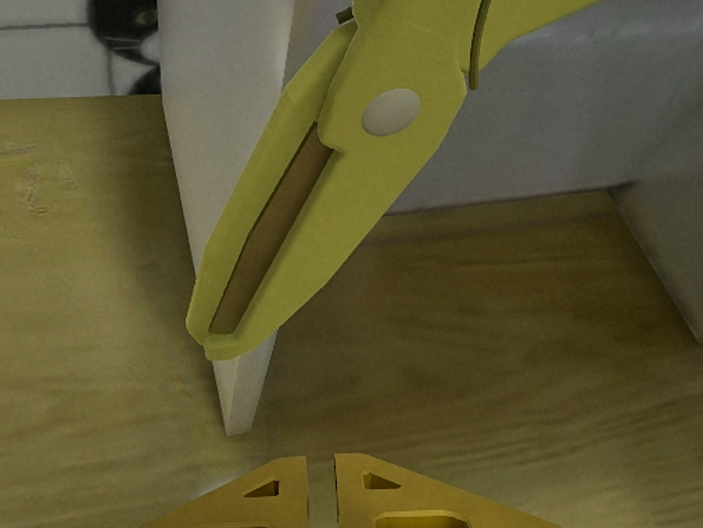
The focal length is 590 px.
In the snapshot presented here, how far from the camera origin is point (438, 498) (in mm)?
74

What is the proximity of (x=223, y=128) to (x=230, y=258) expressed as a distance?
0.093 metres

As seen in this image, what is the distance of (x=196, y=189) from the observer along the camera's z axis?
28.0cm

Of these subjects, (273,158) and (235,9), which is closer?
(273,158)

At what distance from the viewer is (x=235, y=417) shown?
0.915 ft

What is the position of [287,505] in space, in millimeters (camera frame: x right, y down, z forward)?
(-8, 30, 73)

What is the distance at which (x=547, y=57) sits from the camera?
12.33 inches

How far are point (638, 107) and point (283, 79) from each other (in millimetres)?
324

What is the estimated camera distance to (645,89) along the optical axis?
362 mm

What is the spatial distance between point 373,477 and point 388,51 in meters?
0.055

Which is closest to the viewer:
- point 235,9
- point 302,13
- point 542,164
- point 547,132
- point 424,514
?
point 424,514

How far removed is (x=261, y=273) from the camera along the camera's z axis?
10.3 centimetres

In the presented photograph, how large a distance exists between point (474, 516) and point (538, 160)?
351mm

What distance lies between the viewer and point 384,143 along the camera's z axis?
0.080m

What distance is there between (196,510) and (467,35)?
0.214 ft

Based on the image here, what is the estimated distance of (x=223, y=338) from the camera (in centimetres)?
11.8

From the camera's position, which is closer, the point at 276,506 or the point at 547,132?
the point at 276,506

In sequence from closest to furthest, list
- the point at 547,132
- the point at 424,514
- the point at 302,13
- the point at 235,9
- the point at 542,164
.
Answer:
the point at 424,514
the point at 302,13
the point at 235,9
the point at 547,132
the point at 542,164

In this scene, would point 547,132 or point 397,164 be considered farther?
point 547,132

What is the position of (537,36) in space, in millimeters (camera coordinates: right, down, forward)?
(86, -107, 299)

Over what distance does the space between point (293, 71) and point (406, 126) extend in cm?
4.0

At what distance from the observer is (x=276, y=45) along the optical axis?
11.2 cm

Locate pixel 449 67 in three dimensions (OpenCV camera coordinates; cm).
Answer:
(1.1, -2.3, 7.3)
